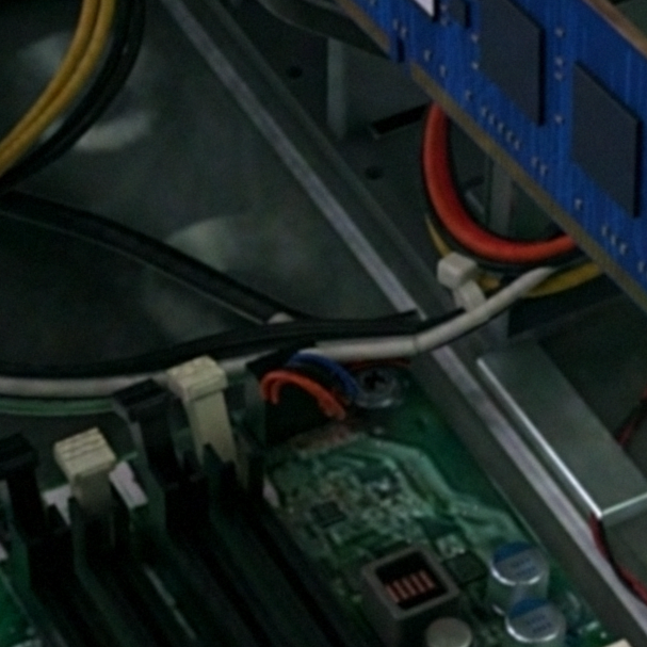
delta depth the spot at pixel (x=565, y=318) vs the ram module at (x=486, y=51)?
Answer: about 7 inches
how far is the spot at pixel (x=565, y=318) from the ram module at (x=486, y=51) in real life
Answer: about 7 inches
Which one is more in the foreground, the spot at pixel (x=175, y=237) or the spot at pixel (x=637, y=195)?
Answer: the spot at pixel (x=637, y=195)
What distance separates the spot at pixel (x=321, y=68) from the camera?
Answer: about 21 inches
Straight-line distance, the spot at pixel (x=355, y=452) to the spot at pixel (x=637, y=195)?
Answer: about 7 inches
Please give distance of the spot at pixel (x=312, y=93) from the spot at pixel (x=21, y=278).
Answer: about 2 inches
